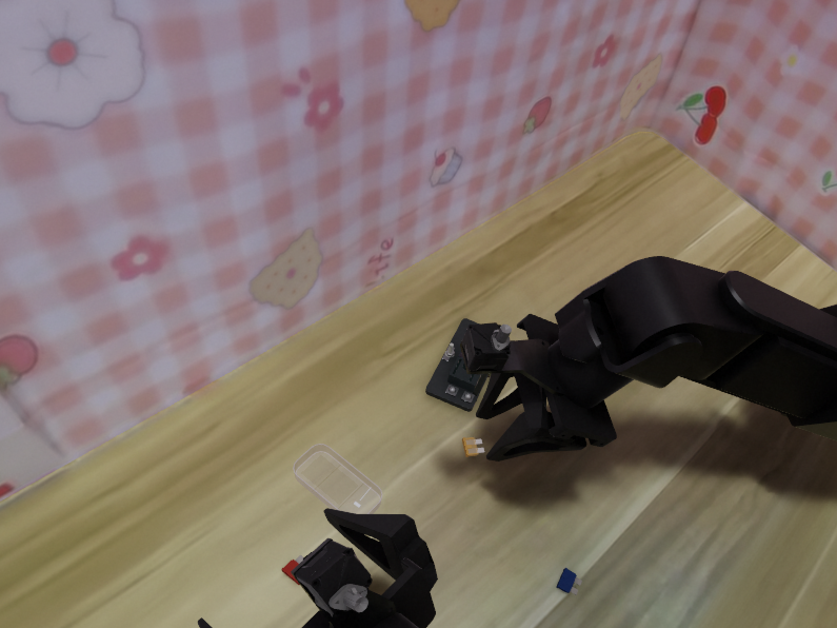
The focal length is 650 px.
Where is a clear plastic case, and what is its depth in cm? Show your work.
Pixel: (354, 492)
Opposite edges: (322, 502), (352, 465)
Size in the image = √((352 − 322)² + (502 − 465)²) = 48 px
Actual size ≈ 4.0 cm
Depth = focal length × actual size / size in the image = 650 × 4.0 / 48 = 54.2 cm
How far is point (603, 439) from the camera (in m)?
0.484
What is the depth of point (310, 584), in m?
0.306
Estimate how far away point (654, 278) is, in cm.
42.8
